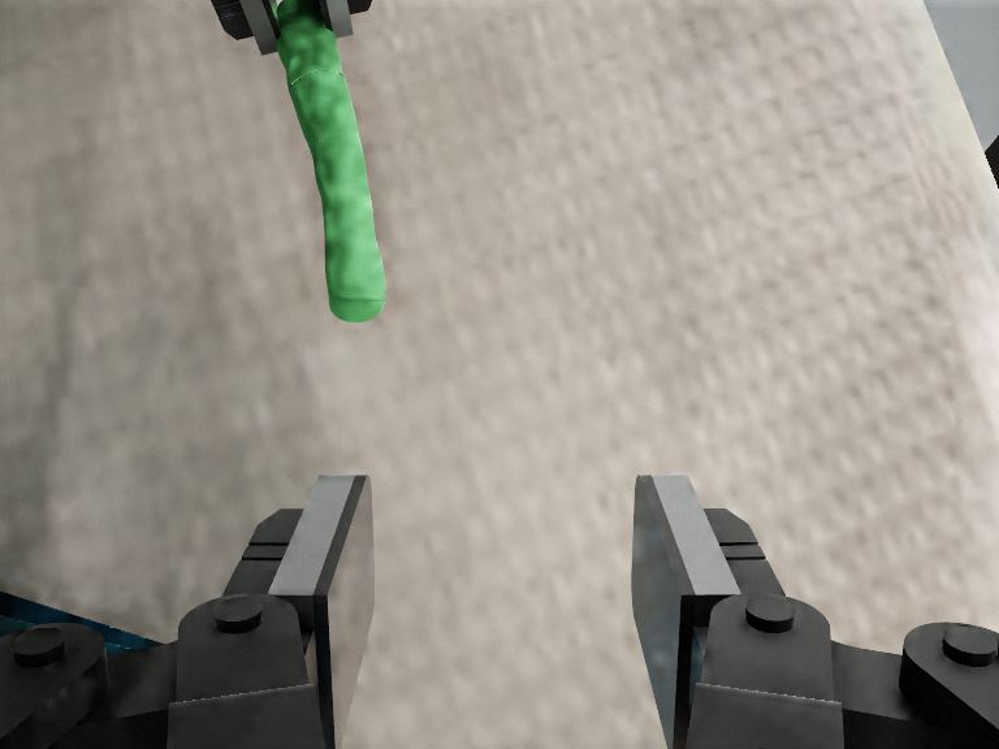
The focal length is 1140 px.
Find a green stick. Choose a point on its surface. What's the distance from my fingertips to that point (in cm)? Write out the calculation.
Where the fingertips would meet: pixel (503, 554), depth: about 15.7 cm
Green stick: pixel (340, 164), depth: about 27.5 cm
Forward = object depth - fingertip depth = 27.5 - 15.7 = 11.8 cm
Right of the fingertips: about -3.9 cm
Down from the fingertips: about -7.6 cm
Straight-line distance = sqrt(forward^2 + right^2 + down^2) = sqrt(11.8^2 + (-3.9)^2 + (-7.6)^2) = 14.6 cm
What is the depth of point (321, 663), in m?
0.13
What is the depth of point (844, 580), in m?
0.28
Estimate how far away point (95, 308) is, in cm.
29.9
